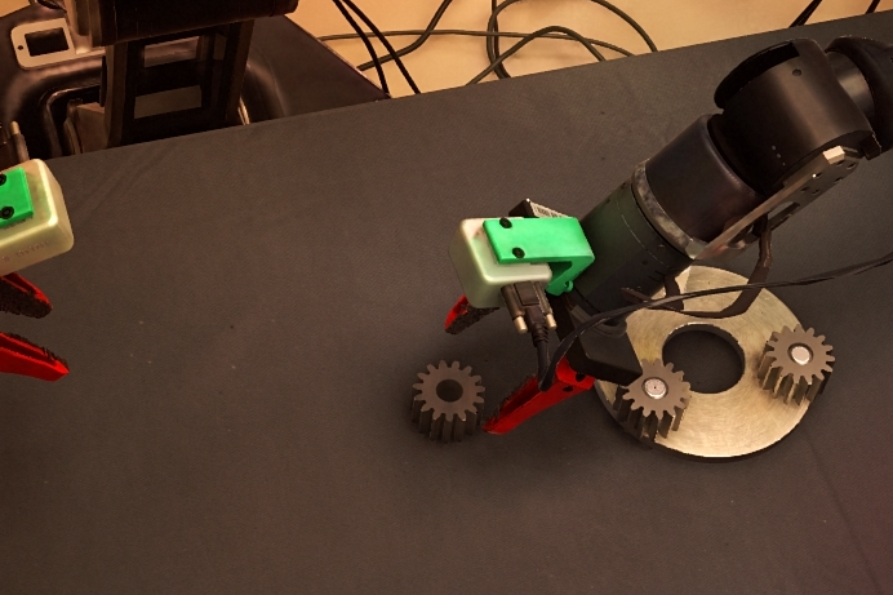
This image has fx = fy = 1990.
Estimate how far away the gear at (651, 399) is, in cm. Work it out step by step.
Actual span: about 4.4 cm
Edges: (637, 438), (663, 368)
Span in pixels = sqrt((663 - 637)^2 + (438 - 368)^2) = 75 px
Depth = focal length * actual span / span in pixels = 1990 * 4.4 / 75 = 116.7 cm
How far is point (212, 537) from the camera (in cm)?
110.2
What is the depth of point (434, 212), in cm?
124.9
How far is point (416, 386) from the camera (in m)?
1.14
